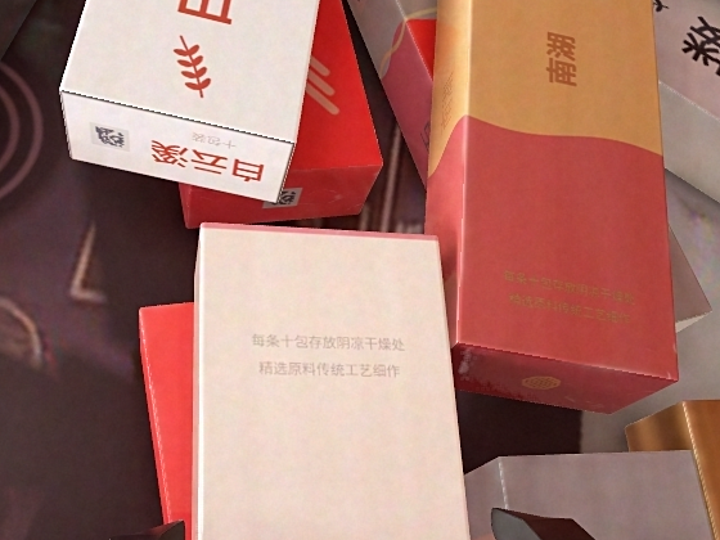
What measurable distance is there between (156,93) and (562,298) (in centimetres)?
17.1

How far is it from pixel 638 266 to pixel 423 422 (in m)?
0.112

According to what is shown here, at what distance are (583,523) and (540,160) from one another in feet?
0.483

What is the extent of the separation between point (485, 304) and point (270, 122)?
0.107m

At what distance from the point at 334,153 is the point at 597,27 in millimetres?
127

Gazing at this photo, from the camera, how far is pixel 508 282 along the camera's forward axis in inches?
11.79

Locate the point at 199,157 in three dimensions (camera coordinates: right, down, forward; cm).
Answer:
(-6.5, -4.5, 32.0)

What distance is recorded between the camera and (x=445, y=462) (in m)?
0.264

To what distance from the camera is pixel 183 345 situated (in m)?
0.306

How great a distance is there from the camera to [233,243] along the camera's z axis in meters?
0.281

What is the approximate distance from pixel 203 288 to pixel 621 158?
0.599 feet

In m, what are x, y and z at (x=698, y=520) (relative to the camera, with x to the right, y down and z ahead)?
(0.140, 0.104, 0.327)

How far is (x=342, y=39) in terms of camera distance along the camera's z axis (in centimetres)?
39.5

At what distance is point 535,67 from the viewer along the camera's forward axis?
0.350 meters

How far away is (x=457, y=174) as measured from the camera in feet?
1.064

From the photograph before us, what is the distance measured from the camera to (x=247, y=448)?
0.819 ft

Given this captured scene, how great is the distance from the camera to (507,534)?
204 mm

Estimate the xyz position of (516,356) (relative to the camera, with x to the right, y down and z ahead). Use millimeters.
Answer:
(57, 32, 290)
